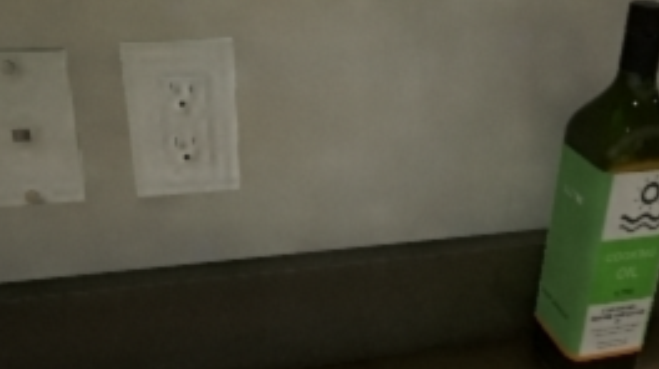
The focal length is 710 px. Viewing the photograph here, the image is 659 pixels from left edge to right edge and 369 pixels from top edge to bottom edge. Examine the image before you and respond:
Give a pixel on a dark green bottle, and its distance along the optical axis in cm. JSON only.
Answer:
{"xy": [612, 302], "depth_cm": 55.6}

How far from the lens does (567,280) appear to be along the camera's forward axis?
1.862ft

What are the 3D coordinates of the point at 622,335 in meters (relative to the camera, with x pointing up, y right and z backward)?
(-0.126, 0.244, -0.574)

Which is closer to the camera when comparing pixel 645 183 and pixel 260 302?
pixel 645 183

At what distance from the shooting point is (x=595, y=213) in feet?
1.710

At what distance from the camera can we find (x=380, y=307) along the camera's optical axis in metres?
0.620

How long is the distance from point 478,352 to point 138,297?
0.301 m

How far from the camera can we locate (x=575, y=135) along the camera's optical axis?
1.764 feet

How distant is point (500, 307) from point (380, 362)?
0.121 metres

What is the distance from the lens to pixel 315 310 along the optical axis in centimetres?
60.8

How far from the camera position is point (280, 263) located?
0.594 metres

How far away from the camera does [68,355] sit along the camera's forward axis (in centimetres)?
58.0

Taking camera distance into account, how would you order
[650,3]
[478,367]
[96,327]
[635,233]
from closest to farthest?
1. [650,3]
2. [635,233]
3. [96,327]
4. [478,367]

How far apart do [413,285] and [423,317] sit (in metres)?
0.037

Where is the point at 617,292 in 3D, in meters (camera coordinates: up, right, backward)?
(-0.087, 0.231, -0.552)

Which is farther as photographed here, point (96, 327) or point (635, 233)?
point (96, 327)

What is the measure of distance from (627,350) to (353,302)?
236 millimetres

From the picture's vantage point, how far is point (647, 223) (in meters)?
0.528
